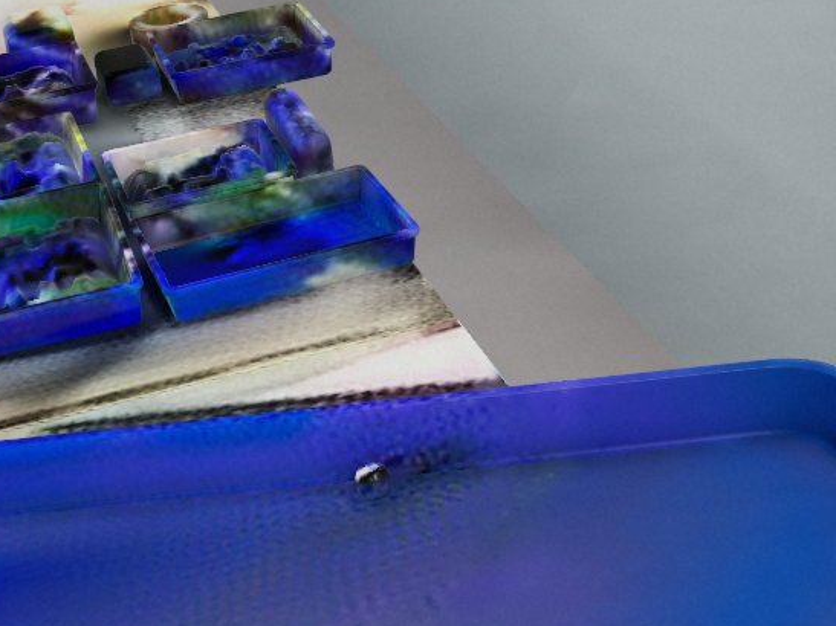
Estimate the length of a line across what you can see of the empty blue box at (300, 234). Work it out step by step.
True span: about 13.7 cm
Edges: (151, 271), (403, 209)
Span in the image = sqrt((403 - 151)^2 + (271 - 209)^2) = 260 px
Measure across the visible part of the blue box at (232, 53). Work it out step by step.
True span: about 11.5 cm
Edges: (160, 68), (328, 34)
Span in the image = sqrt((328 - 160)^2 + (68 - 34)^2) = 171 px
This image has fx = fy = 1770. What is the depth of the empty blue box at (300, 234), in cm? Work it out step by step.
Depth = focal length * true span / span in the image = 1770 * 13.7 / 260 = 93.3 cm
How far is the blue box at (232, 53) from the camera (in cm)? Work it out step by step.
Depth = focal length * true span / span in the image = 1770 * 11.5 / 171 = 119.0 cm
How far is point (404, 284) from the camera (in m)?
0.902
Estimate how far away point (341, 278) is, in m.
0.910
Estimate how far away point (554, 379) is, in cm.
224.2
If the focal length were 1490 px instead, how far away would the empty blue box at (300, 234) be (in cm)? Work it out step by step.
Depth = focal length * true span / span in the image = 1490 * 13.7 / 260 = 78.5 cm
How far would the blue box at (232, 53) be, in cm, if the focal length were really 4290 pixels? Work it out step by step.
Depth = focal length * true span / span in the image = 4290 * 11.5 / 171 = 288.5 cm
